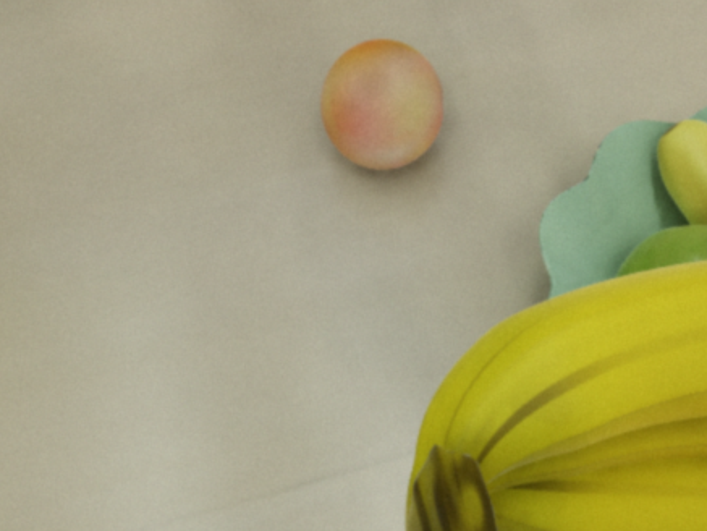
Robot, how far are your fingertips from the peach located at (406, 115)? A rough figure will do. Spell it out. -> Thirty centimetres
